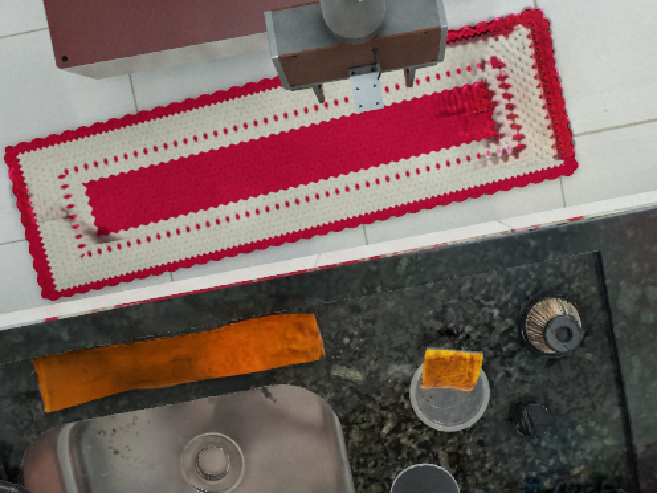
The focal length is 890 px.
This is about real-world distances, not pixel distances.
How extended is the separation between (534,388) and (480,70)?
41.69 inches

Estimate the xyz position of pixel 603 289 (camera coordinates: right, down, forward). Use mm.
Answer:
(383, 60, 1233)

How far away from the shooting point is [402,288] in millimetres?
1224

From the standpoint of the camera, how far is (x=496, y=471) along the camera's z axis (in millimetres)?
1269

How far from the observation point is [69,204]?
7.164ft

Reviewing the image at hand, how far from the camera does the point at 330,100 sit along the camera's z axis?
2.132m

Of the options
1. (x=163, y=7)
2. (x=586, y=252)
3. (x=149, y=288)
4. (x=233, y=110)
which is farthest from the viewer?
(x=233, y=110)

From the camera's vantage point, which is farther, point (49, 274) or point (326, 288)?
point (49, 274)

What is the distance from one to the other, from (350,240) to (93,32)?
2.495 ft

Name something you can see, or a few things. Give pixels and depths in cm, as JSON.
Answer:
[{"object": "pleated vacuum filter", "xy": [559, 331], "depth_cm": 117.2}, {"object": "orange cloth strip", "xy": [268, 349], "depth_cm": 125.8}]

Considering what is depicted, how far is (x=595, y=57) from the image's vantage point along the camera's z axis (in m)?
2.103

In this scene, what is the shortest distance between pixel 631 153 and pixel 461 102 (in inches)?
16.78

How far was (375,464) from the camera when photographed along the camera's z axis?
4.182 ft

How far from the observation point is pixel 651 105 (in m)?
2.109

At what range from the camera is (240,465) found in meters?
1.458

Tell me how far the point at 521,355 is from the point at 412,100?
3.318ft

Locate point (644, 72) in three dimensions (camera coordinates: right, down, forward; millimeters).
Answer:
(751, -414, 2102)

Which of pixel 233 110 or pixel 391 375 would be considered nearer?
pixel 391 375
